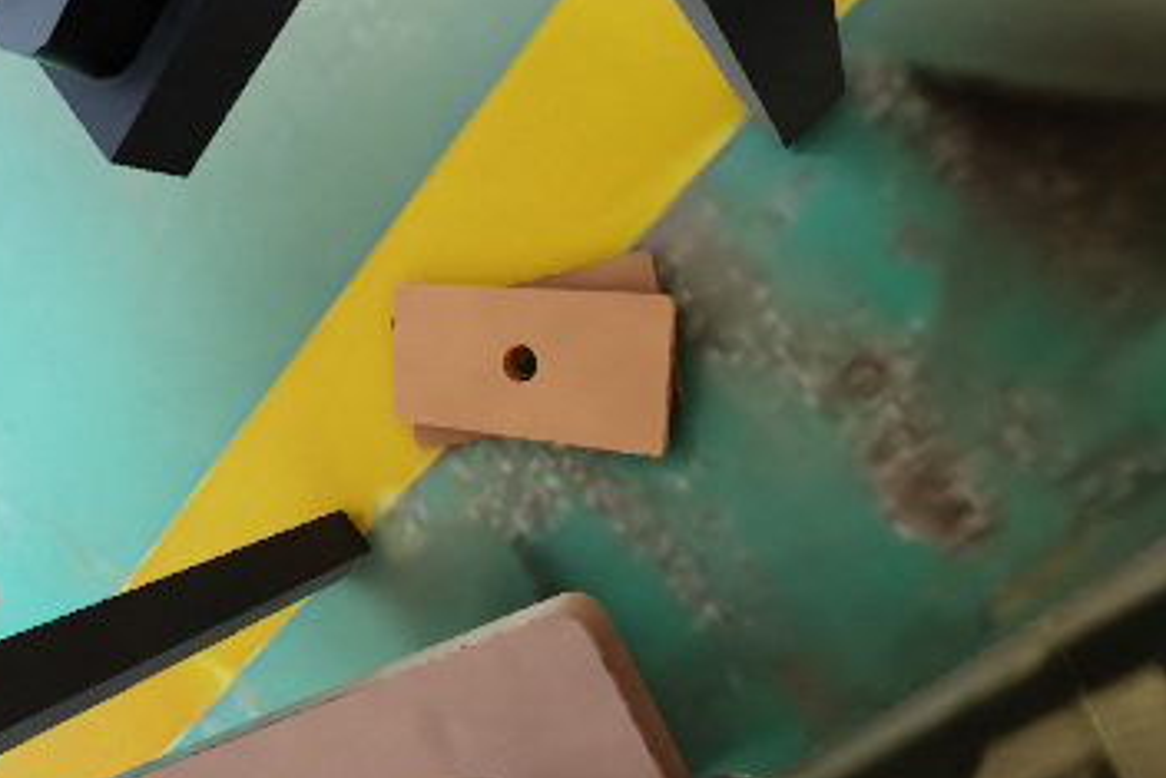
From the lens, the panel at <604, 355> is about 17 in away.
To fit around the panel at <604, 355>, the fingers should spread 4 in.
